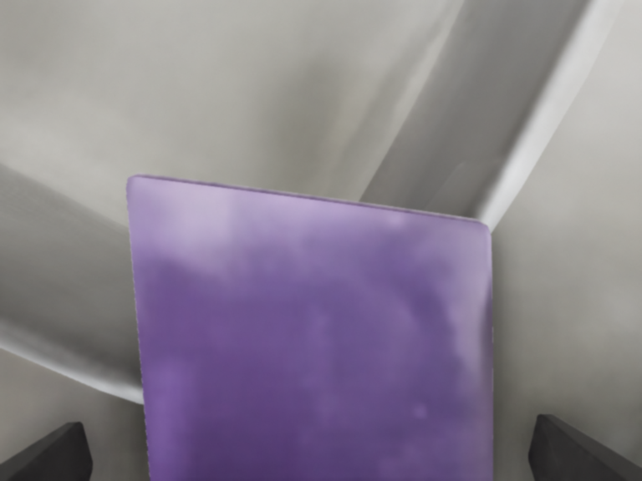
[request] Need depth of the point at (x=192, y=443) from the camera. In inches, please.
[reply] about 3.8 inches
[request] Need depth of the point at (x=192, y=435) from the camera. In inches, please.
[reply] about 3.8 inches
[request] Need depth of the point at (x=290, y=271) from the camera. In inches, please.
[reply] about 3.7 inches
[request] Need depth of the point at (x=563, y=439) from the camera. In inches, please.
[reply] about 3.7 inches
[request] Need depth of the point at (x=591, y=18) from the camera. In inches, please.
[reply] about 4.6 inches
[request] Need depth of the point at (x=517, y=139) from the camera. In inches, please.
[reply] about 4.7 inches
